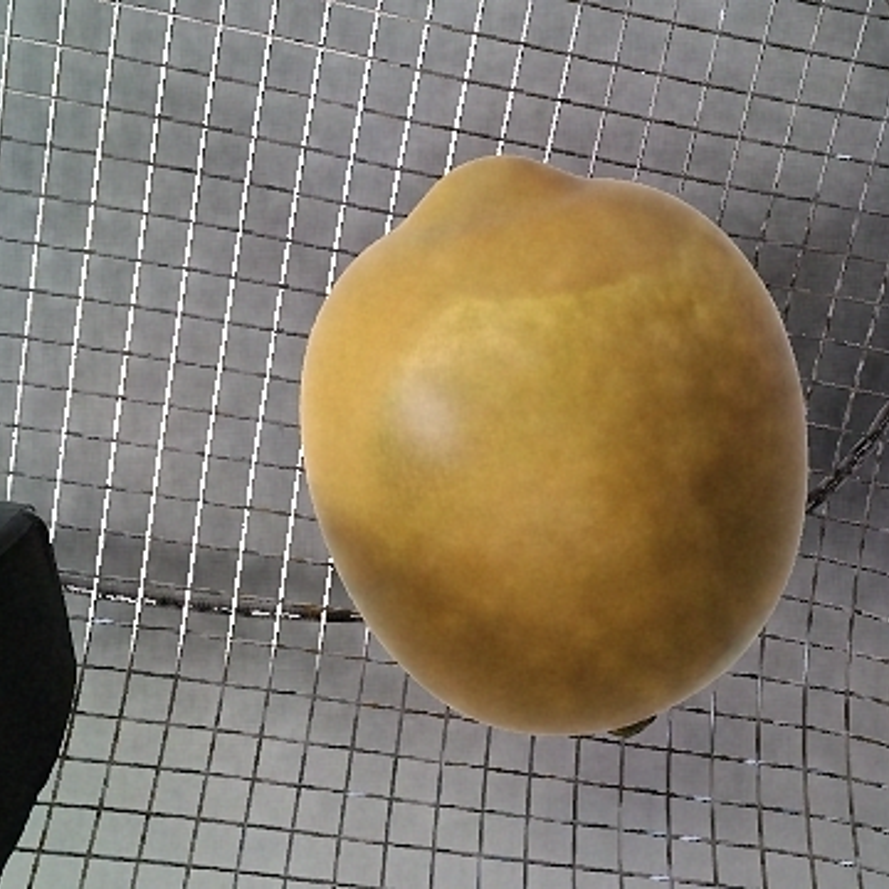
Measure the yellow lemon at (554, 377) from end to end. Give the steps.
Physical size: about 6.0 cm
Endpoints: (545, 735), (560, 170)
Size in pixels = sqrt((560 - 545)^2 + (735 - 170)^2) = 565 px
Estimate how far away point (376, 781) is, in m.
0.198
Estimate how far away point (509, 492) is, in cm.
11.5
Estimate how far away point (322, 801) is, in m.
0.198
